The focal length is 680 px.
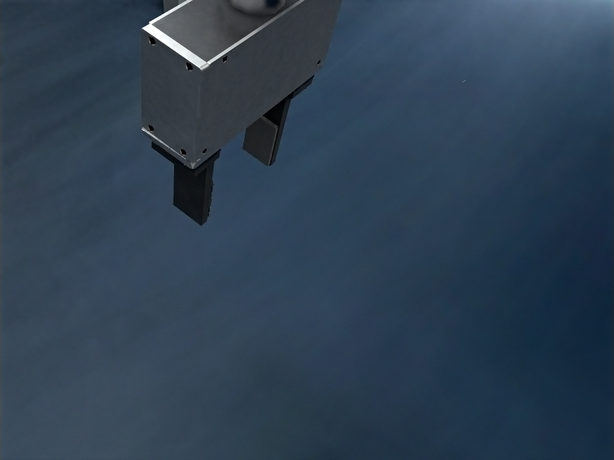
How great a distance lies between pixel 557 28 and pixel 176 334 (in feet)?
3.44

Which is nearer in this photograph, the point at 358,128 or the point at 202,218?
the point at 202,218

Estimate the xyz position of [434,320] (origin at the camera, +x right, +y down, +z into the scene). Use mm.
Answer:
(168, 119, 891)

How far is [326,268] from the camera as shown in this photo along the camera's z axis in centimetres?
93.1

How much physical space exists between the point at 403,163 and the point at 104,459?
0.63 metres

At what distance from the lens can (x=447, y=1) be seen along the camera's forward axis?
4.720ft

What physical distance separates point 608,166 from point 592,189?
7.6 cm

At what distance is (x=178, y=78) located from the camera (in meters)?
0.37

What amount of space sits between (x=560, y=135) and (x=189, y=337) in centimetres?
73.7

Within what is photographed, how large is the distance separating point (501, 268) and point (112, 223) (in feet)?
1.81

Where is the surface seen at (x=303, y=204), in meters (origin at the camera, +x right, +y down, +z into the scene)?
(-0.005, -0.038, 1.006)

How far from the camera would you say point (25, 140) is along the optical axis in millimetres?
1037

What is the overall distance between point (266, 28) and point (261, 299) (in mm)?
541

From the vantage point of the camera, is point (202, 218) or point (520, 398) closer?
point (202, 218)

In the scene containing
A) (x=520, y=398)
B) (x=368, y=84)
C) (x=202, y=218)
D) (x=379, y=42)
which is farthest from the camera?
(x=379, y=42)

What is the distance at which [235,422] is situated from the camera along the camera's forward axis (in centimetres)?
77.0

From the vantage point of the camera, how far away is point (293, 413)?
785 mm

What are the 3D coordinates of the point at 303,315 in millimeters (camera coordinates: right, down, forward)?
(-5, 111, 876)

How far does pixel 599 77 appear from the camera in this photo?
1.30 meters

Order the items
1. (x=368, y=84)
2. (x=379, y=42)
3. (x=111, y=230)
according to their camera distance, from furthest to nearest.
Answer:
(x=379, y=42), (x=368, y=84), (x=111, y=230)

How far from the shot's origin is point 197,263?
914 millimetres

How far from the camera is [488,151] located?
1127mm

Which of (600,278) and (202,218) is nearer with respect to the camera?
(202,218)
